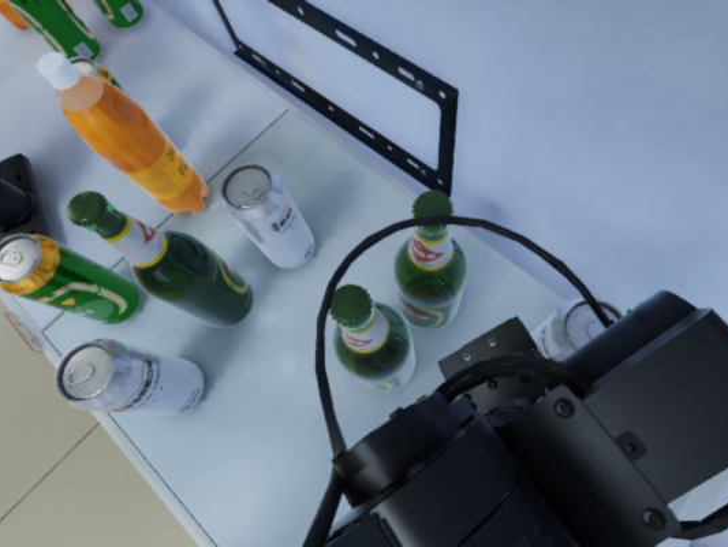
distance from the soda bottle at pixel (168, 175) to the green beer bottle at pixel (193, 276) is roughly 18.0 cm
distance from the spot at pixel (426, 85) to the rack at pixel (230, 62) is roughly 44.4 cm
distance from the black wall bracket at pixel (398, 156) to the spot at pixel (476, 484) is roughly 57.5 cm
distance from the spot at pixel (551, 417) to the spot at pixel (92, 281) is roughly 53.4 cm
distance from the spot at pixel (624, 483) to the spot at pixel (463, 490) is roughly 6.5 cm
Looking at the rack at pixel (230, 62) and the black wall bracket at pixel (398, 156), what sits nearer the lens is the black wall bracket.
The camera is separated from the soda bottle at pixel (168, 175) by 55.2 cm.
